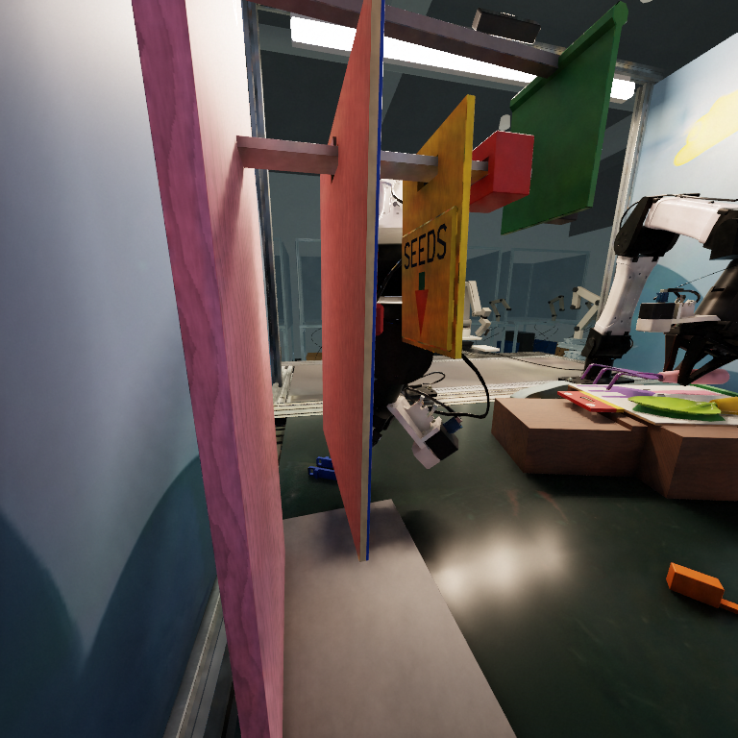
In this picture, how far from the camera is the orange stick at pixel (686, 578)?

About 23.3 centimetres.

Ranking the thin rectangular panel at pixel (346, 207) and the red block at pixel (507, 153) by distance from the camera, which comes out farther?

The red block is farther.

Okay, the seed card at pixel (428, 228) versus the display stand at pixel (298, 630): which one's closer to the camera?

The seed card is in front.

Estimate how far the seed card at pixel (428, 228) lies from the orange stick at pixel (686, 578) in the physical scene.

Just about 34.8 centimetres.

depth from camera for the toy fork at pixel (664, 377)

Roughly 47.5 centimetres from the viewpoint.

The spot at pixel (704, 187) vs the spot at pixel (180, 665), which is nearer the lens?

The spot at pixel (180, 665) is nearer the lens.

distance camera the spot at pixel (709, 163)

It's 79.7 centimetres away.

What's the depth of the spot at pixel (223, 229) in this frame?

The camera is 8.2 centimetres from the spot at pixel (223, 229).

